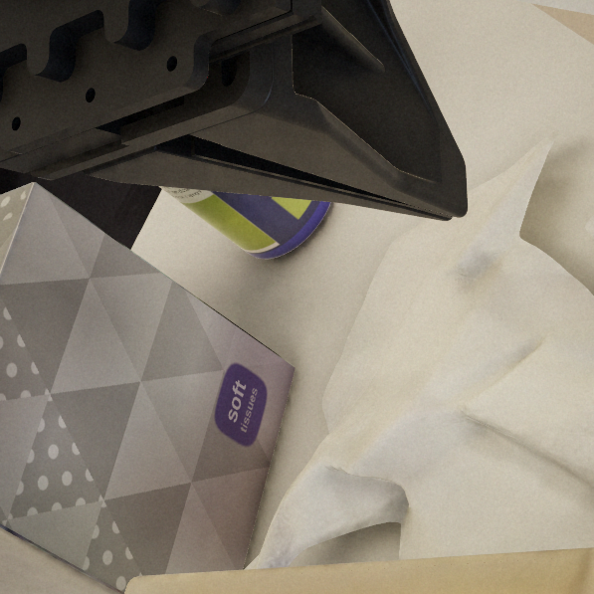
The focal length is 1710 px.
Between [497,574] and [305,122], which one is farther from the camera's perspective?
[497,574]

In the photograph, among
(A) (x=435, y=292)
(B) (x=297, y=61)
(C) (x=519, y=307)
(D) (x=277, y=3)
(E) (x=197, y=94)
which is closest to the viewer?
(D) (x=277, y=3)

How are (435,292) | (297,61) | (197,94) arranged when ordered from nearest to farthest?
(197,94) < (297,61) < (435,292)

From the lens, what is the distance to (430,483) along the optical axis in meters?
0.526

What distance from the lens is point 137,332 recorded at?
1.938 feet

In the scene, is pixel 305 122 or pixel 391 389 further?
pixel 391 389

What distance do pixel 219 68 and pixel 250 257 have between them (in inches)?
16.90

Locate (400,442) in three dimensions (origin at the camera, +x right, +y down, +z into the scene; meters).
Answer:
(0.032, 0.045, 0.528)

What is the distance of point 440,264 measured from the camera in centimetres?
59.3

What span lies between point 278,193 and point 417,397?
0.706 ft

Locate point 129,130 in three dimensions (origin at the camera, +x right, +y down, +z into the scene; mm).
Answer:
(-28, -28, 291)

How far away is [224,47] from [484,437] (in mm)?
274

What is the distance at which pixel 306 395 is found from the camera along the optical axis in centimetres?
63.3

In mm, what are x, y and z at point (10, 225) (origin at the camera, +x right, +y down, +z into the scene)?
(-95, -24, 566)

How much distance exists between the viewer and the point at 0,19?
0.961ft

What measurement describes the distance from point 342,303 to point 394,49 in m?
0.318

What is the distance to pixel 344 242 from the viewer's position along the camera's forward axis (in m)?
0.666

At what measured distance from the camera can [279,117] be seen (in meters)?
0.281

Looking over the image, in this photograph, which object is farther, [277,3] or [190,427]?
[190,427]

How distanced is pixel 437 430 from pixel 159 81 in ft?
0.899

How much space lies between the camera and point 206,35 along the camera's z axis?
26.4cm

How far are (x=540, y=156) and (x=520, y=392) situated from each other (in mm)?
105

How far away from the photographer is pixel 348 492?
0.546 m
